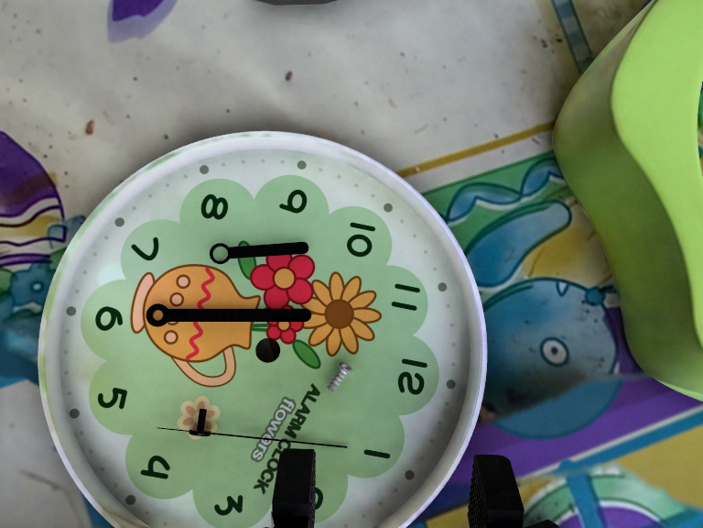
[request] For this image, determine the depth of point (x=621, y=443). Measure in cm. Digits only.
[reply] 22.3
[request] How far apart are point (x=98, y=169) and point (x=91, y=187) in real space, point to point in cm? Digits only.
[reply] 0.6
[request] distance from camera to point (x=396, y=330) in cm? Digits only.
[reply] 21.1
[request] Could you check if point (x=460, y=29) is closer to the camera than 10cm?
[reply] no
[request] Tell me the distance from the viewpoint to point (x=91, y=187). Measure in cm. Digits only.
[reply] 21.9
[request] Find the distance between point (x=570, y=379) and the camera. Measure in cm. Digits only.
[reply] 22.5
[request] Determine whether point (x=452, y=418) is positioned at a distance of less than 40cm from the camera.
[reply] yes
